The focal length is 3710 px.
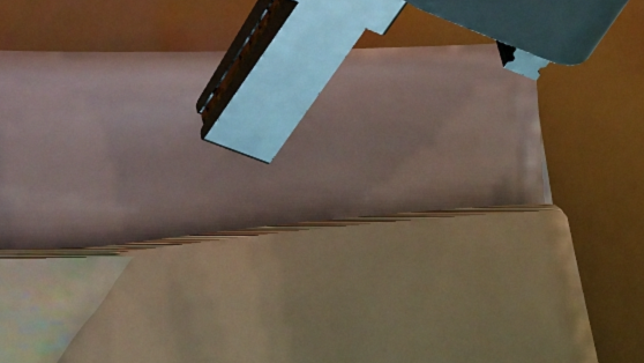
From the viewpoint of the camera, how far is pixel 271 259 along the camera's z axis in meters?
0.860

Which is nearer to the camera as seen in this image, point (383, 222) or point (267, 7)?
point (267, 7)

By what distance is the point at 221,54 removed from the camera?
904 mm

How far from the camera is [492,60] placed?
0.911 metres

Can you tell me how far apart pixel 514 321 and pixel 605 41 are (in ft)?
0.554

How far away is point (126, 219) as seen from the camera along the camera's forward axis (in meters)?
0.880

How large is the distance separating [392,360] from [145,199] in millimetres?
78

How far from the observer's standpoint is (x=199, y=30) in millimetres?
993

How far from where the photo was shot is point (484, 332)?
850 millimetres

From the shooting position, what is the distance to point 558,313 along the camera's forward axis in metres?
0.855

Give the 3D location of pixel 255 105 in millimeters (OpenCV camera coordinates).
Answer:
(-13, -15, 741)

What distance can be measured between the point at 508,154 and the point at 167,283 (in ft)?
0.315

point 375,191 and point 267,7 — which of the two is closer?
point 267,7

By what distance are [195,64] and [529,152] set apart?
0.275ft

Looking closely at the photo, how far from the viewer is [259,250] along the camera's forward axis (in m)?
0.862

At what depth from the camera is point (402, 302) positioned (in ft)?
2.802

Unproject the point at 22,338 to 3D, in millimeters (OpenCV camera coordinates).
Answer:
(-68, 36, 847)

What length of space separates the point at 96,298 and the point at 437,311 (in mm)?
79

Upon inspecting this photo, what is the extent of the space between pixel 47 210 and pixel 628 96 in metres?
0.193

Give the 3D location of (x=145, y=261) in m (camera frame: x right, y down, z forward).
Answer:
(-0.041, 0.019, 0.861)
